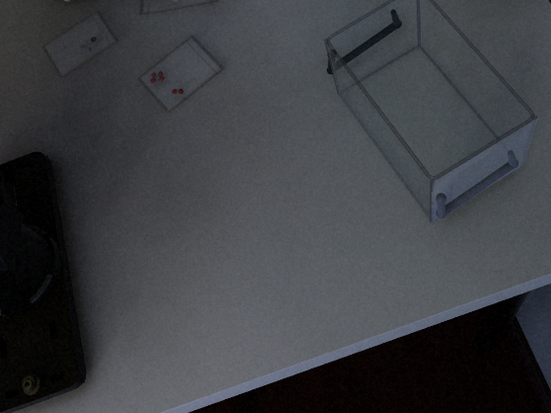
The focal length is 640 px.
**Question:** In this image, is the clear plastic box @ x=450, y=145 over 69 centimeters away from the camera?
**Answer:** No.

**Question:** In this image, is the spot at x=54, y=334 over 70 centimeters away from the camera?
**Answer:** No.

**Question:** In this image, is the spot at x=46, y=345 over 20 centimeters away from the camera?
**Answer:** Yes.

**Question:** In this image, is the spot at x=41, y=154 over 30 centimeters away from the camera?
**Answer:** Yes.

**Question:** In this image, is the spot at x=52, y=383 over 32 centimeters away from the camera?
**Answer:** Yes.

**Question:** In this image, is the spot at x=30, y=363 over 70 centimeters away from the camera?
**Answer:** No.

